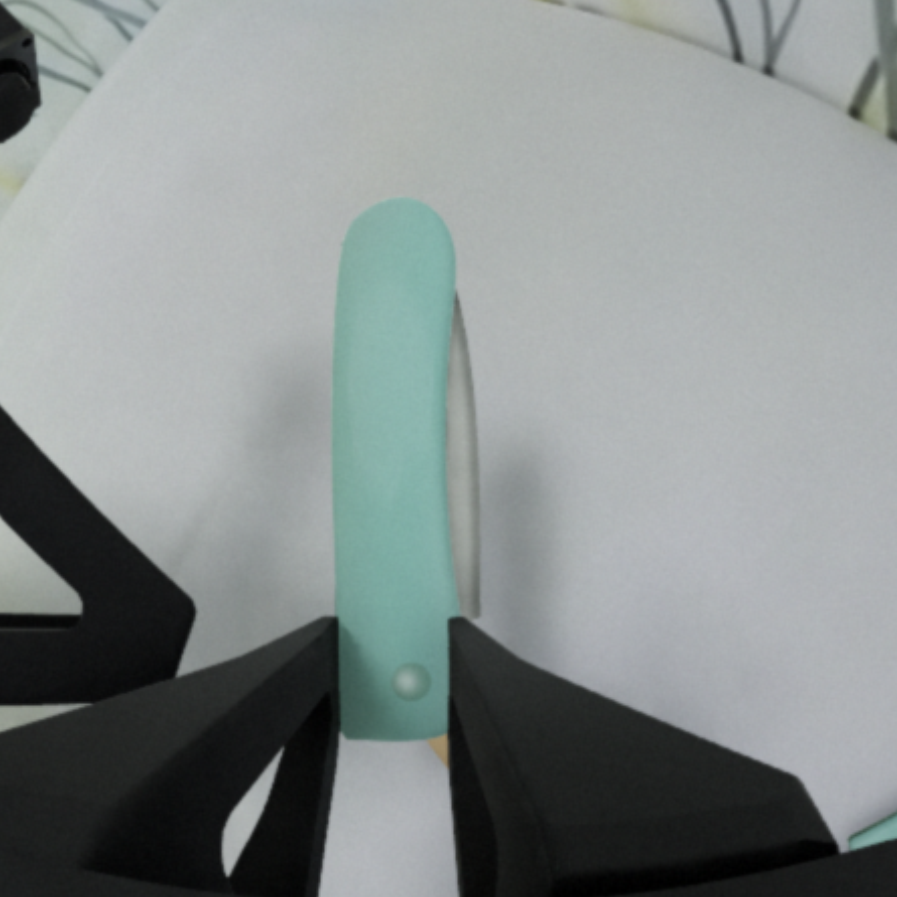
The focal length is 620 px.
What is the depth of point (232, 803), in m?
0.050
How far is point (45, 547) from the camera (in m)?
0.068
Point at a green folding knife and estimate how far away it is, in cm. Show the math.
Position in the image: (398, 637)
Opposite edges: (331, 470), (479, 467)
Apparent span = sqrt((479 - 331)^2 + (470 - 467)^2) = 148 px
True span: about 2.6 cm
Depth = focal length * true span / apparent span = 620 * 2.6 / 148 = 10.9 cm
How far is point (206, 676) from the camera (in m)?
0.062
